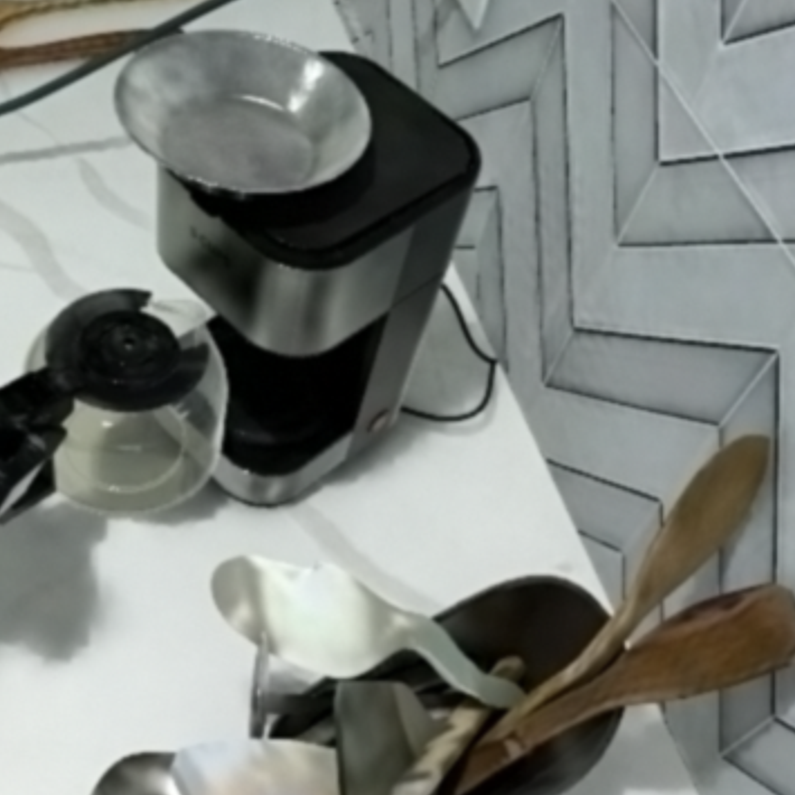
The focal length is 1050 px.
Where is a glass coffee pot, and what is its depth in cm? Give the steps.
Location: (153, 352)
Edge pixels: (77, 300), (127, 516)
Span in pixels = sqrt((127 - 77)^2 + (516 - 300)^2) = 222 px
True span: about 13.4 cm
Distance from the camera = focal length * true span / span in pixels = 1050 * 13.4 / 222 = 63.4 cm
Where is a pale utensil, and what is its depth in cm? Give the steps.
Location: (366, 625)
Edge pixels: (347, 678), (386, 600)
Span in pixels = sqrt((386 - 347)^2 + (678 - 600)^2) = 87 px
True span: about 4.5 cm
Distance from the camera = focal length * true span / span in pixels = 1050 * 4.5 / 87 = 54.3 cm
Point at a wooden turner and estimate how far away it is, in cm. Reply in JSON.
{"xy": [719, 652], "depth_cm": 55.8}
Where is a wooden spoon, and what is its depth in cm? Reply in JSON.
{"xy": [677, 538], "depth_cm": 55.8}
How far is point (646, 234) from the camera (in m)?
0.657
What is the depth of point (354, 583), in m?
0.544
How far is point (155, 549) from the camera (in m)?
0.723
